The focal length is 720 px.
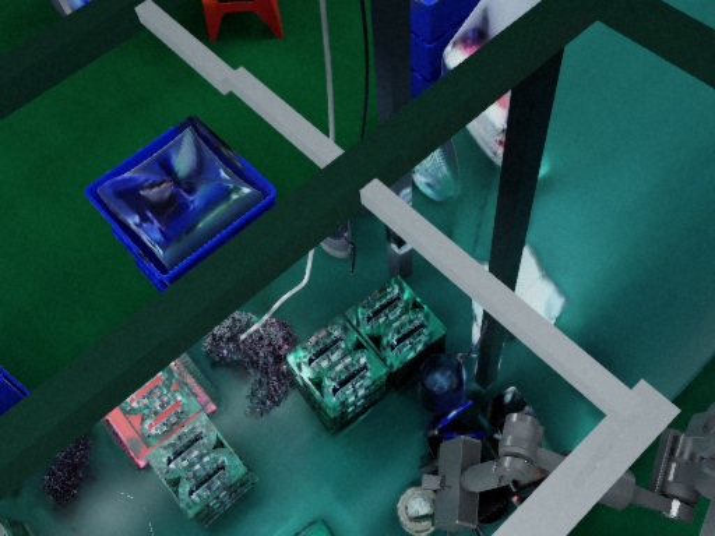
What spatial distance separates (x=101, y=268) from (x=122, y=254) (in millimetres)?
99

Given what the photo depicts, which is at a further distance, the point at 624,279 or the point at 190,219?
the point at 190,219

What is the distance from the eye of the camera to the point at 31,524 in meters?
1.63

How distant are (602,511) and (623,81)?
1333 mm

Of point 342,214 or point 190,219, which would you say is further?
point 190,219

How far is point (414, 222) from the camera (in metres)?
0.62

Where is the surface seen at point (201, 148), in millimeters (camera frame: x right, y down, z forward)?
(-491, -377, 2258)

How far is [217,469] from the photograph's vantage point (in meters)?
1.56

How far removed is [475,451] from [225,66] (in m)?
0.92

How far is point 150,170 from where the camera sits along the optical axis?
2.20 metres

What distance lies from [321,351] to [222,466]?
33.4 cm

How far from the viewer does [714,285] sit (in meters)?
1.77

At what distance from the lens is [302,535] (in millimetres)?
1528

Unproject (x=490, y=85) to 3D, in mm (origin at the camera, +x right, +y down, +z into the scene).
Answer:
(129, -176, 692)

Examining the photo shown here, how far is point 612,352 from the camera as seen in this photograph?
171.0 centimetres

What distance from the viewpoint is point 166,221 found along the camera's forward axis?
210.5 cm

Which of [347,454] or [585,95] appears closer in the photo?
[347,454]
